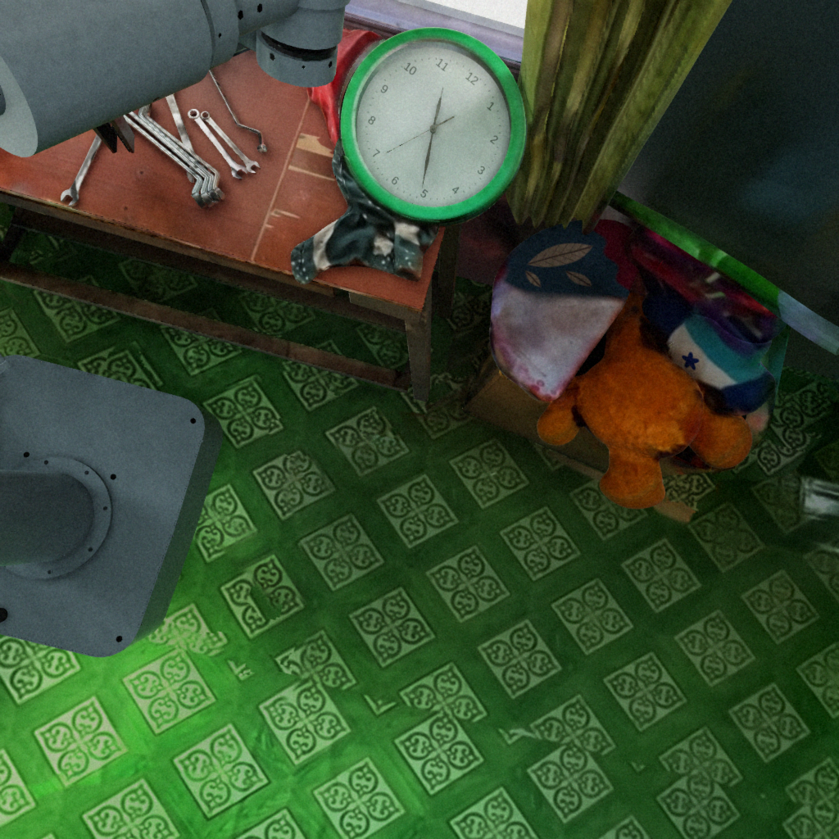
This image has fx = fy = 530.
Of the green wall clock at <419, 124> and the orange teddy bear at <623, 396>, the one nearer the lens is the green wall clock.
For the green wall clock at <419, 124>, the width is 0.283 m.
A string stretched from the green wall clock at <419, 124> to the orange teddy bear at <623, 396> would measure 0.590 m.
